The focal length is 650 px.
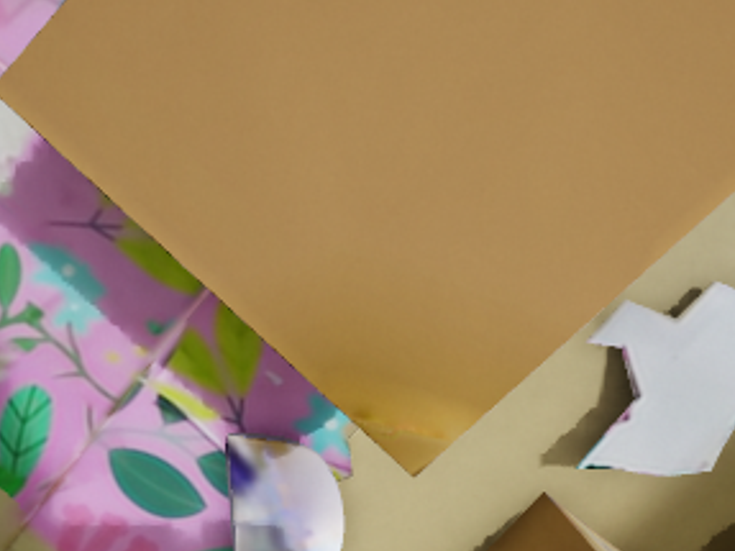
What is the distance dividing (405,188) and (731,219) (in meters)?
0.13

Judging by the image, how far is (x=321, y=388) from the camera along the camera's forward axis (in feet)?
0.43

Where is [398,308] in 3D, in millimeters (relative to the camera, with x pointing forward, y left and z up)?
(131, -5, -7)

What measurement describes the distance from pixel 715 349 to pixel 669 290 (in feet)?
0.07

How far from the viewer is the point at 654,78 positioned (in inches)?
5.16

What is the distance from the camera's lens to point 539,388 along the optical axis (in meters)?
0.21

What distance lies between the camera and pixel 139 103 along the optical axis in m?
0.12

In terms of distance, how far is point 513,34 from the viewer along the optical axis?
0.415ft

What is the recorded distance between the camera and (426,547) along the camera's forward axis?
8.55 inches

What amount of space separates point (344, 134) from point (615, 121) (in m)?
0.05

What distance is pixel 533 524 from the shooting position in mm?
212

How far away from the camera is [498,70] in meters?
0.13

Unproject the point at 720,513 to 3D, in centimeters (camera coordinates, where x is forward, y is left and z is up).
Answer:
(23.1, -12.0, -8.3)

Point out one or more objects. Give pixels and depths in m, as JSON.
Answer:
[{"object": "white torn paper scrap", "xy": [677, 431], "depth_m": 0.201}, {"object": "glossy half-round scrap", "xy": [267, 521], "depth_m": 0.201}]

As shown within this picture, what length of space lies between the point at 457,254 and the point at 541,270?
1.7cm
